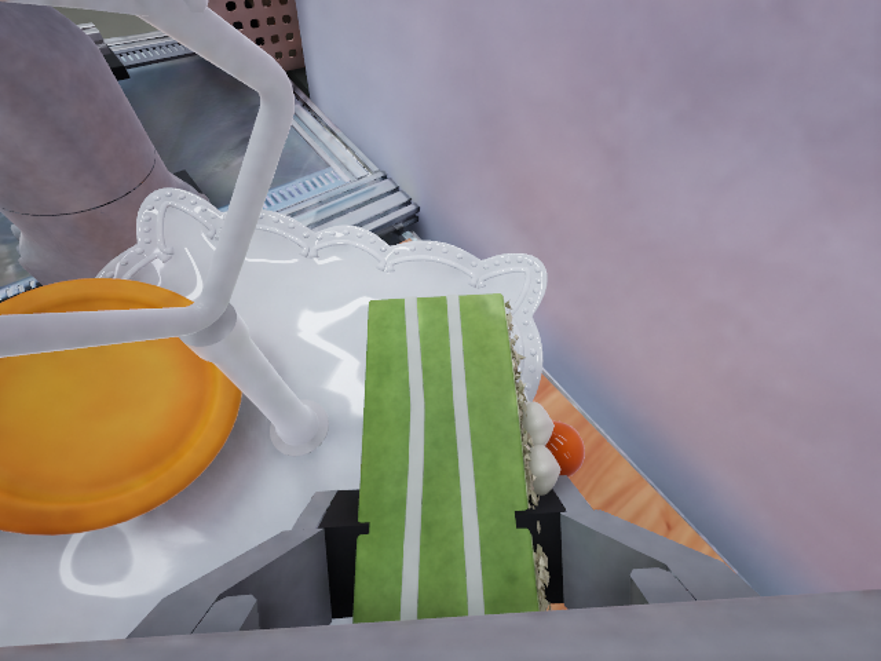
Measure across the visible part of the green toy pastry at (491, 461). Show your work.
Actual size ~ 4.8 cm
Opposite edges: (360, 455), (580, 466)
Size in the image = sqrt((580 - 360)**2 + (466 - 455)**2) = 220 px
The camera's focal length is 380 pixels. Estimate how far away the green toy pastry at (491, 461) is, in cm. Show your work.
Distance = focal length * actual size / size in the image = 380 * 4.8 / 220 = 8.3 cm
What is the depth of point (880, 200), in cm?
19.4
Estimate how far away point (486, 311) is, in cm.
8.8
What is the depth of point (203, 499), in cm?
10.9
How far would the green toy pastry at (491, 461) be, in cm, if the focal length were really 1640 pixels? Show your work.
Distance = focal length * actual size / size in the image = 1640 * 4.8 / 220 = 35.8 cm
